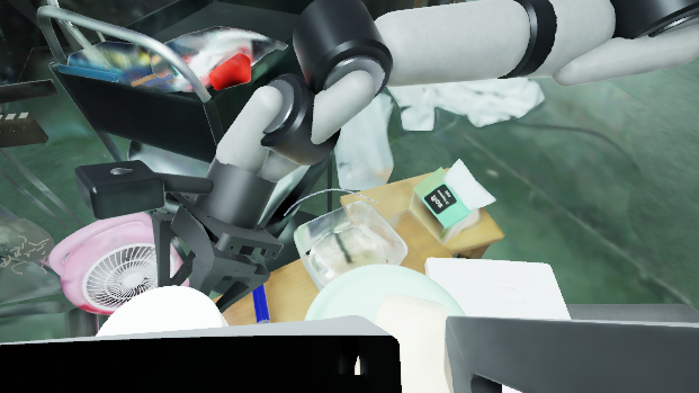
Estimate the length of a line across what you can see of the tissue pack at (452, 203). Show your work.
Real span ≈ 11.6 cm
Edge pixels: (427, 176), (466, 219)
Apparent span = √((466 − 427)² + (219 − 176)²) = 58 px
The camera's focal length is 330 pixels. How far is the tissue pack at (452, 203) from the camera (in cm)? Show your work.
Distance = focal length × real span / apparent span = 330 × 11.6 / 58 = 66.0 cm
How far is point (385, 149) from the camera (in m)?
0.844
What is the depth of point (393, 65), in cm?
24.9
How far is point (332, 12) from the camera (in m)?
0.229
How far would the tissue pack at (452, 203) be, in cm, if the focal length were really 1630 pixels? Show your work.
Distance = focal length × real span / apparent span = 1630 × 11.6 / 58 = 326.0 cm
